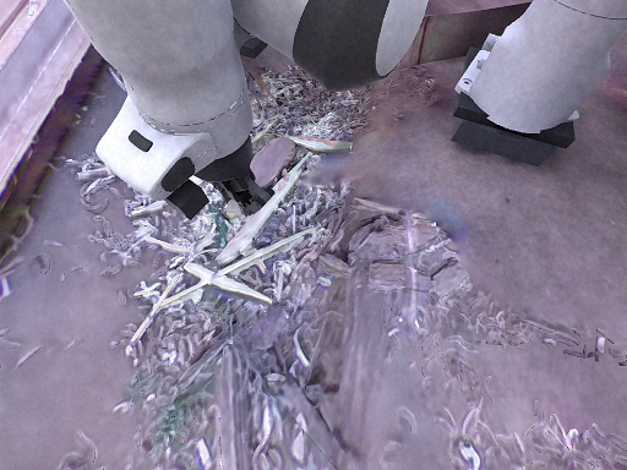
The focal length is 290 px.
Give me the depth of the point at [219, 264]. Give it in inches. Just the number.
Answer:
18.1
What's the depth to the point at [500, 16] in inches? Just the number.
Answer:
21.8
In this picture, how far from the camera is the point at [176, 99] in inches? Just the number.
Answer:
7.6
